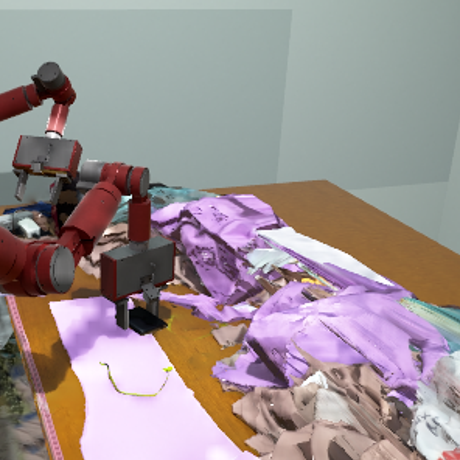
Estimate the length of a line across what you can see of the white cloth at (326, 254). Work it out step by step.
True size ≈ 29.1 cm
Edges: (270, 230), (394, 285)
Apparent size = √((394 - 270)² + (285 - 230)²) = 136 px
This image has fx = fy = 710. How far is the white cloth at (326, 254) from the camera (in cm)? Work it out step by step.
Distance = focal length · true size / apparent size = 710 · 29.1 / 136 = 151.9 cm
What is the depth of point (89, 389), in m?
1.224
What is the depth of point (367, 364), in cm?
115.9
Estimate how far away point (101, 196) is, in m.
1.216
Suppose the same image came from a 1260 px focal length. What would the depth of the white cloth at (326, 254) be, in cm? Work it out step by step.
Distance = focal length · true size / apparent size = 1260 · 29.1 / 136 = 269.6 cm
